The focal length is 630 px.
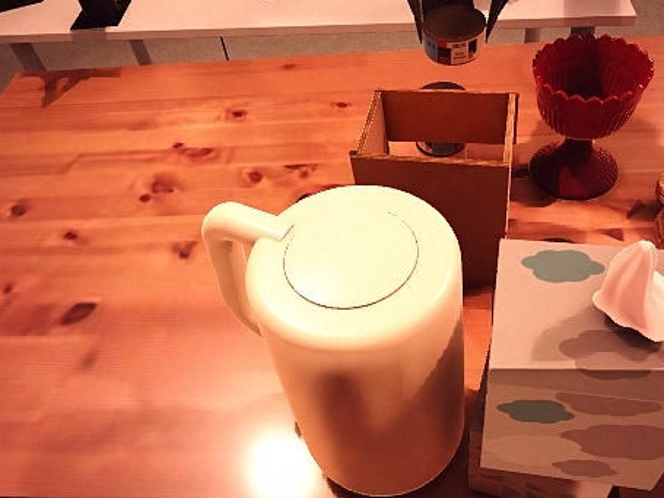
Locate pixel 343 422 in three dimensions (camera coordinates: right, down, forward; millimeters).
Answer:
(8, 123, 441)

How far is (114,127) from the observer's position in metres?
1.014

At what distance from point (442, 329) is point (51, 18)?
1146mm

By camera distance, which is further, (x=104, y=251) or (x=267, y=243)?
(x=104, y=251)

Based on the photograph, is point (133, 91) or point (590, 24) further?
point (133, 91)

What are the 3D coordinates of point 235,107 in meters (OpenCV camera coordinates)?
(-0.148, -0.219, 1.004)

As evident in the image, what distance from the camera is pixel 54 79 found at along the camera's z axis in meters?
1.138

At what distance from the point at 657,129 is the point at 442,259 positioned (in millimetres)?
585

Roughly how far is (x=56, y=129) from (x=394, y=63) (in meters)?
0.545

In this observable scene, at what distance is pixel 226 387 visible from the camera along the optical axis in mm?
665

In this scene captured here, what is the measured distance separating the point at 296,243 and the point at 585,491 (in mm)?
300

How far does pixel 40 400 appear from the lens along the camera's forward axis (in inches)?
27.25

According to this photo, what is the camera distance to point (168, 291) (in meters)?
0.769

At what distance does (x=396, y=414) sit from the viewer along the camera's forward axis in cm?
43.2

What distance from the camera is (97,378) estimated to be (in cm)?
69.9

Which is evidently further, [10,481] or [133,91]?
[133,91]

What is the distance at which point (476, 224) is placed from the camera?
0.632 m
